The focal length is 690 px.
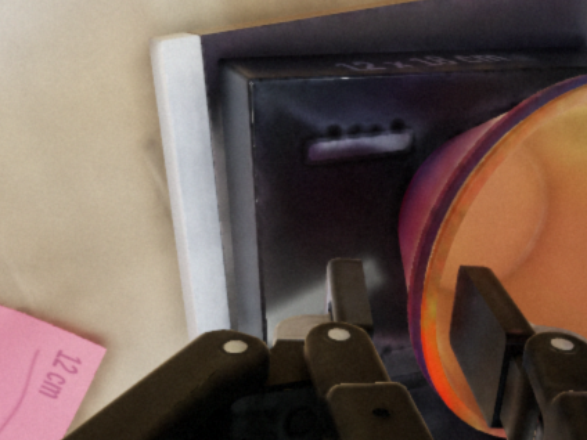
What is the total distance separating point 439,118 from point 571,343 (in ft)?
0.449

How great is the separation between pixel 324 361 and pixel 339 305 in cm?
2.8

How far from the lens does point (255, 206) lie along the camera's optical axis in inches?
9.13

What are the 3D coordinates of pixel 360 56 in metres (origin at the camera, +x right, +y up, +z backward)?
(0.024, 0.060, -0.253)

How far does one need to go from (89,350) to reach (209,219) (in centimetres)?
7.3

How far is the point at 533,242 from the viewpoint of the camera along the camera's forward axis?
27.3cm

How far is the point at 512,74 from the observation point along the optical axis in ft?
0.821

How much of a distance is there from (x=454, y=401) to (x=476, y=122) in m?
0.103

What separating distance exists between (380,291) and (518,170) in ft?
0.226

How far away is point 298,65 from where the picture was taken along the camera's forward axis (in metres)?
0.235

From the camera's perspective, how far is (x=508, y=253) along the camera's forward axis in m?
0.271

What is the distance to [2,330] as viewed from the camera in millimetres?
256

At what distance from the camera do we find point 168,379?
10.5cm

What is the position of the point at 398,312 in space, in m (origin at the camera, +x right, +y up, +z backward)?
(0.041, -0.036, -0.268)

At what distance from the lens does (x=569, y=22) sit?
292mm

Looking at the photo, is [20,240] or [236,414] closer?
[236,414]

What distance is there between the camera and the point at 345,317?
0.133 m

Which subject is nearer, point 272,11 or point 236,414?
point 236,414

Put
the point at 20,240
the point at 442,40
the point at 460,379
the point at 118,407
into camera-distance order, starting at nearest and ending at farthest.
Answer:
the point at 118,407 → the point at 460,379 → the point at 20,240 → the point at 442,40

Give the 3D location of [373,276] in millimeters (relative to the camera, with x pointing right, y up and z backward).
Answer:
(30, -21, -258)

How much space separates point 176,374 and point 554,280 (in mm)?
199

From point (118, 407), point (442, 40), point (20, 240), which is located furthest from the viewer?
point (442, 40)

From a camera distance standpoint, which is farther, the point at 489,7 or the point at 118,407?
the point at 489,7
